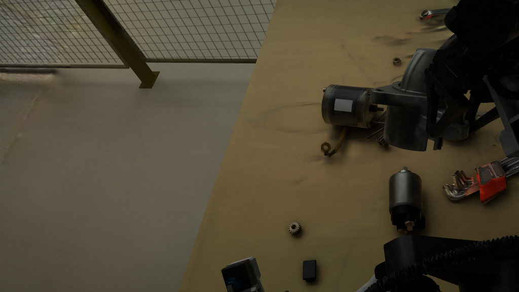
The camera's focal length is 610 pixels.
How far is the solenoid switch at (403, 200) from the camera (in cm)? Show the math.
Real span ≈ 4.9 cm
Edge pixels: (388, 202), (422, 199)
Span in the image = √((422 − 388)² + (202 − 199)²) = 34 px
Distance from the camera = focal length × real span ÷ span in the image = 610 × 4.9 ÷ 34 = 87.9 cm
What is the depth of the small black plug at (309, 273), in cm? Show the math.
Real span ≈ 3.3 cm
Edge pixels: (309, 260), (309, 282)
Span in the image = 282 − 260 = 22 px
Distance from the camera = focal length × real span ÷ span in the image = 610 × 3.3 ÷ 22 = 91.5 cm
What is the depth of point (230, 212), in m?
1.058
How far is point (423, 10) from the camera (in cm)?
115.7
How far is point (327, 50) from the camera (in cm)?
120.4
